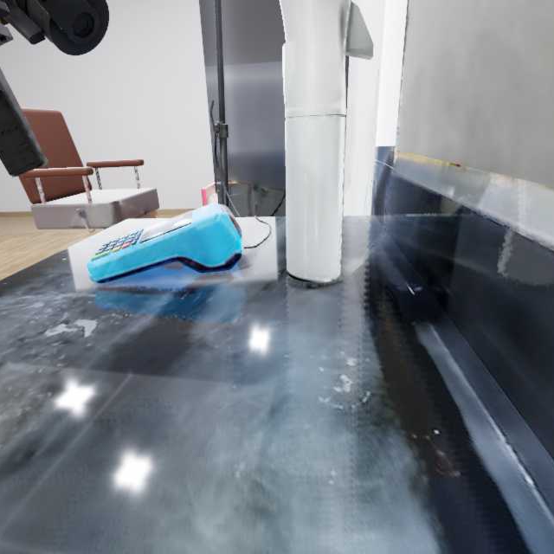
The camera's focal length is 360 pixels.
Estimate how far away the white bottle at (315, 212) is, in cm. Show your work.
Real span ≈ 14.7 cm
Edges: (315, 117), (315, 283)
Apparent span = 283 - 117 = 166 px
Distance from the camera = focal length × real span / apparent span = 360 × 14.7 / 166 = 31.9 cm
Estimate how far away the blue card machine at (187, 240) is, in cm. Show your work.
Real span ≈ 15.7 cm
Edges: (97, 250), (242, 234)
Apparent span = √((242 - 97)² + (250 - 234)²) = 146 px
Distance from the camera = focal length × real span / apparent span = 360 × 15.7 / 146 = 38.7 cm
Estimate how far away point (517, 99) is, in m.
0.186
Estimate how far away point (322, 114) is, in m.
0.293
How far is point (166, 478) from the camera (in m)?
0.160
